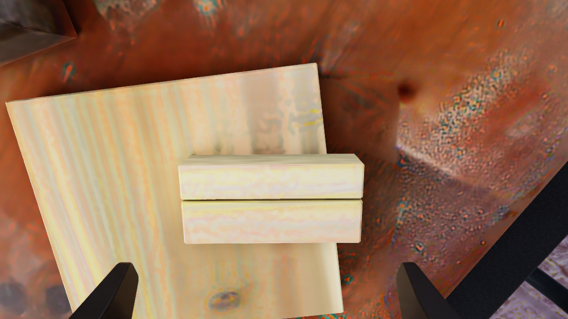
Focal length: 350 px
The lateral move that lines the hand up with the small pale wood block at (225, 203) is 0.018 m left.
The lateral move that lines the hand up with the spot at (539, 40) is 0.124 m right.
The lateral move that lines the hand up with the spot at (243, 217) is 0.010 m left.
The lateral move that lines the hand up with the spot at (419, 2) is 0.067 m right.
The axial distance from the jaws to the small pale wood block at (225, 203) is 0.031 m.
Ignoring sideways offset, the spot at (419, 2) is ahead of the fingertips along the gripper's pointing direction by 0.101 m.
